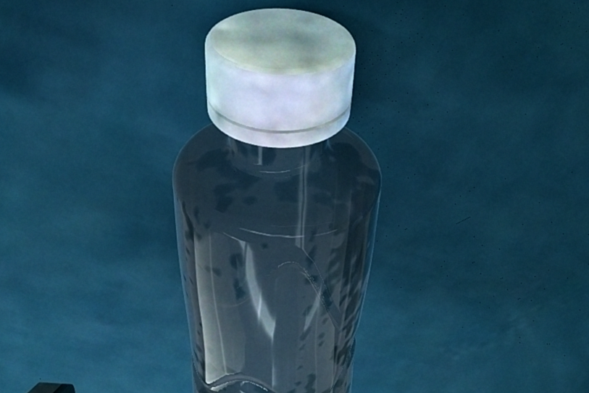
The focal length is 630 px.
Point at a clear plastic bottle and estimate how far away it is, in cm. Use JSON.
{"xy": [275, 362], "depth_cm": 16.2}
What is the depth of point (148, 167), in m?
0.187
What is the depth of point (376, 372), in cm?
25.3
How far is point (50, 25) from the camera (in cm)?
15.8
